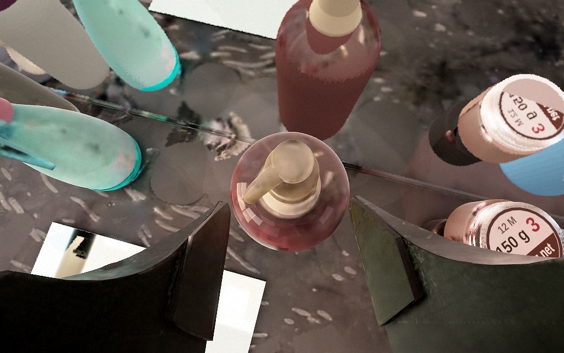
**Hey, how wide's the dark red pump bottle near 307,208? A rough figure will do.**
Probably around 0.09 m.

